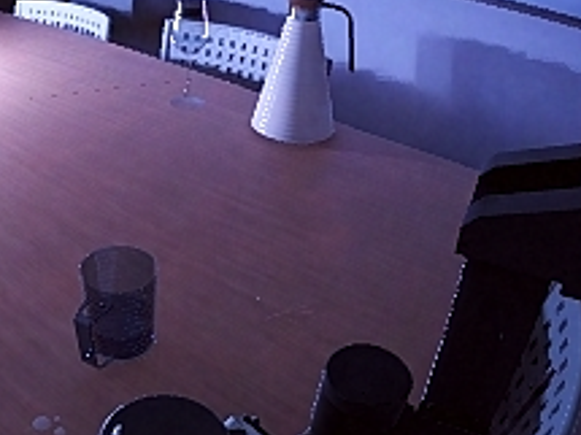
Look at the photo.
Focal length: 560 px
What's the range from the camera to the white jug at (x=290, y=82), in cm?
About 100.0 cm from the camera.
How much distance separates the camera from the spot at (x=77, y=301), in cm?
Looks like 60.1 cm.
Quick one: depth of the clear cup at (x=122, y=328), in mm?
Looks like 508 mm.
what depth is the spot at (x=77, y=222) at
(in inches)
Maybe 28.8 in.
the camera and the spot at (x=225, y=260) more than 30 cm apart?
yep
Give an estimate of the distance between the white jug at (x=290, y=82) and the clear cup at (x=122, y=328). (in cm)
Looks like 62.4 cm.
